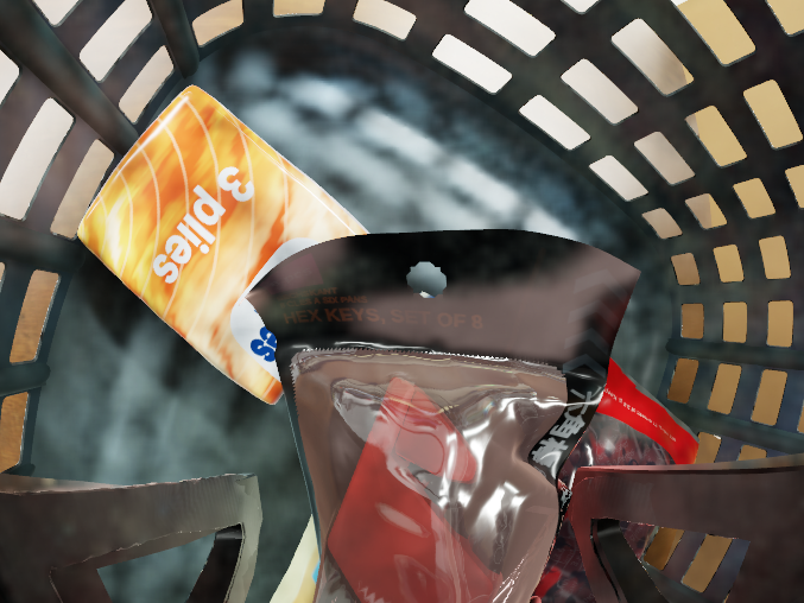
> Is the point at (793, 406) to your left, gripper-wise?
No.
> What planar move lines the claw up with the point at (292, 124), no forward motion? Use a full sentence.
The lateral and vertical move bringing the gripper in line with the point at (292, 124) is 4.0cm to the left and 10.4cm up.
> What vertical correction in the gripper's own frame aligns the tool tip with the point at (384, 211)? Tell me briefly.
Move the gripper 7.4cm up.
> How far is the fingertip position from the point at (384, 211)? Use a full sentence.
The gap between the jaw tips and the point at (384, 211) is about 8.9cm.
